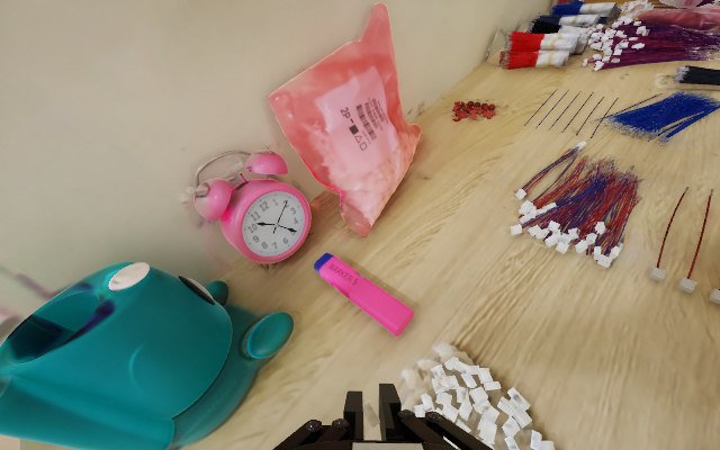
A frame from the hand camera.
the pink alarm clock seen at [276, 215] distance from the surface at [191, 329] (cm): 12.0
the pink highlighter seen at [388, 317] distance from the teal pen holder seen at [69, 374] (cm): 20.3
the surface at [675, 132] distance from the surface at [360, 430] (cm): 47.4
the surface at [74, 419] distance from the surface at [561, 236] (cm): 37.7
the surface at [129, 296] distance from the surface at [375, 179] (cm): 23.6
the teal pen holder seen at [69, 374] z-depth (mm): 160
